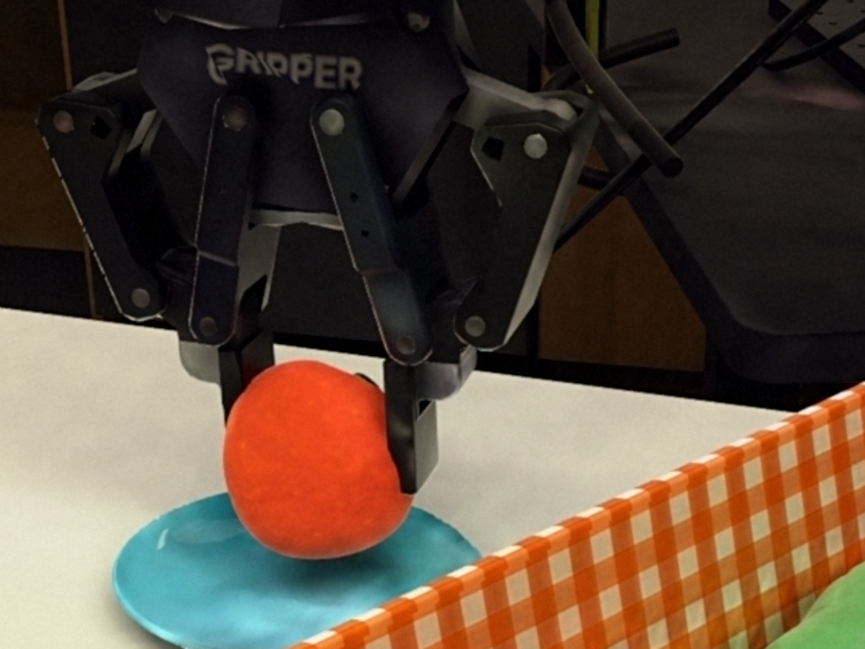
For the red toy located at column 300, row 431, the width is 1.7 inches.
The red toy located at column 300, row 431 has a depth from the camera of 19.6 inches.
